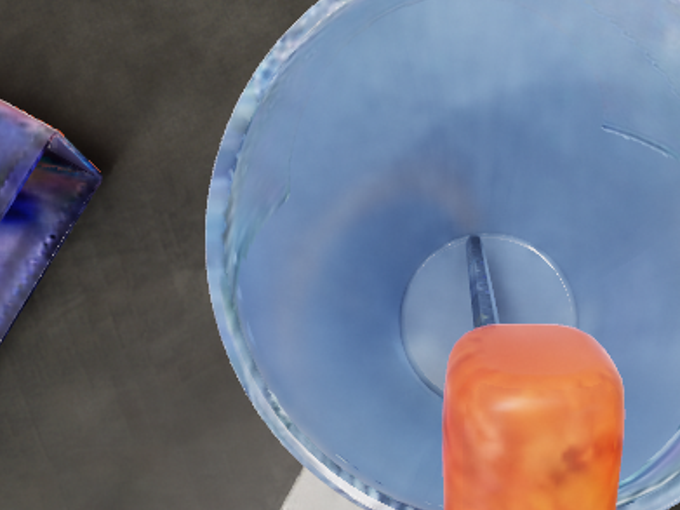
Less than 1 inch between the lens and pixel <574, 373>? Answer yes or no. No
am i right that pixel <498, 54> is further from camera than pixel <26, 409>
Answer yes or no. No
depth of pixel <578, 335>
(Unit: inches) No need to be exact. Roughly 3 inches
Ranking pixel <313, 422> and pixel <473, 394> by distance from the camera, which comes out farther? Pixel <313, 422>
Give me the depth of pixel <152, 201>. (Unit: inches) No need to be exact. Roughly 11 inches
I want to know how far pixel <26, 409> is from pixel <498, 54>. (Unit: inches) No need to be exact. Roughly 8 inches
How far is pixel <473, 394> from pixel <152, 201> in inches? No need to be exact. Roughly 8 inches
